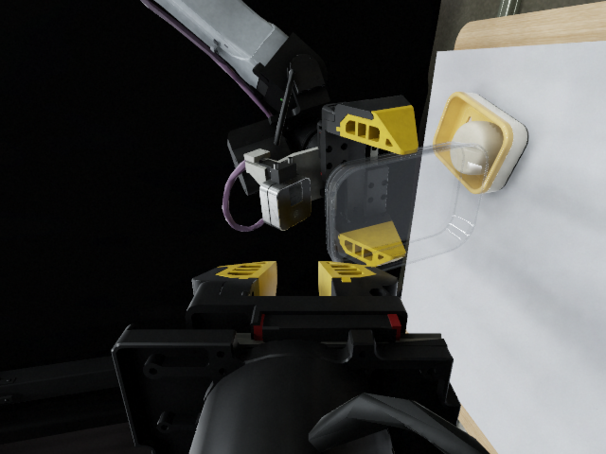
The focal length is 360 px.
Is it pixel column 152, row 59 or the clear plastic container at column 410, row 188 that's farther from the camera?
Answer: Pixel column 152, row 59.
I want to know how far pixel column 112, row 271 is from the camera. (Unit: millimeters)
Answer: 1351 mm.
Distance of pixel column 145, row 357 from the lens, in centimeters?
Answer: 10.6 cm.
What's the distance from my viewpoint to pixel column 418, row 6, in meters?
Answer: 1.277 m.
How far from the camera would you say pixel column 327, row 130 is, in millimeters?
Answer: 307 mm.
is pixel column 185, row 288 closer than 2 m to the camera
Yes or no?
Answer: Yes.
